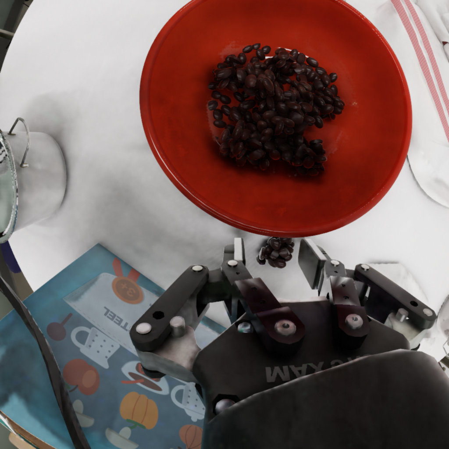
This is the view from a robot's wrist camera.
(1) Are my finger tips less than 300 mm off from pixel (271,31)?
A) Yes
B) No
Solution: A) Yes
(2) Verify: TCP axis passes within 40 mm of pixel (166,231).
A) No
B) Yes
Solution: A) No
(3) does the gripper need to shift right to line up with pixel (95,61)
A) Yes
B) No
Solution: B) No
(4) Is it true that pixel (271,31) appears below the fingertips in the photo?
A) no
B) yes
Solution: A) no
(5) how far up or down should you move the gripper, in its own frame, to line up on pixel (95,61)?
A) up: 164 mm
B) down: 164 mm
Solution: A) up: 164 mm
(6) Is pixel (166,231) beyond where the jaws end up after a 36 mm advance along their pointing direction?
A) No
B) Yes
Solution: A) No
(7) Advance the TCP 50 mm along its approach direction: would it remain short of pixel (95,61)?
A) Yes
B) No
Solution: B) No
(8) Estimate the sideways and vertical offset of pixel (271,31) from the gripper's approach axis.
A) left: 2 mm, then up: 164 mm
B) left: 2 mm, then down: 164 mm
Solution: A) left: 2 mm, then up: 164 mm
